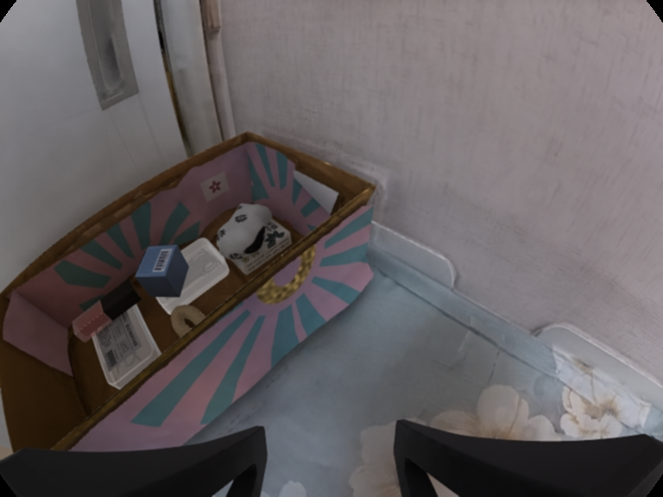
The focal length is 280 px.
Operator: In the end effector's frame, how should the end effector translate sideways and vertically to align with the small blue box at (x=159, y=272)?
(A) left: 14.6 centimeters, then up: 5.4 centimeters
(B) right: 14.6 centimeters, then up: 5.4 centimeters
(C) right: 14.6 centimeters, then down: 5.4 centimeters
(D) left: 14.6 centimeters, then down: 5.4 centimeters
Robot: (A) left: 14.6 centimeters, then up: 5.4 centimeters
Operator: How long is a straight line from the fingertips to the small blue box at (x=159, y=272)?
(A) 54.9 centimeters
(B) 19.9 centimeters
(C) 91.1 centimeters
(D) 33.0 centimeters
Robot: (B) 19.9 centimeters
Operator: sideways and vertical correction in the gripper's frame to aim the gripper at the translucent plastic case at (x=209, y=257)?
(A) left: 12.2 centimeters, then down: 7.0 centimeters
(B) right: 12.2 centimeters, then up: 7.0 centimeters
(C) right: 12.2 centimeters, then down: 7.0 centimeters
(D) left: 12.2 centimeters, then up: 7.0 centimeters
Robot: (D) left: 12.2 centimeters, then up: 7.0 centimeters
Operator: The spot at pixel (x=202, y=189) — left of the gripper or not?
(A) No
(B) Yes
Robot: (B) Yes
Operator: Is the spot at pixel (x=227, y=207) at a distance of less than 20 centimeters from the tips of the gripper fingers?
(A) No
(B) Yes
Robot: (A) No
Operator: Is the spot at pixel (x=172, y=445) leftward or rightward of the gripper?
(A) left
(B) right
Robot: (A) left
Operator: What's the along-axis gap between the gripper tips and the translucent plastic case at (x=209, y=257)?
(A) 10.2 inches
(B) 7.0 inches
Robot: (B) 7.0 inches
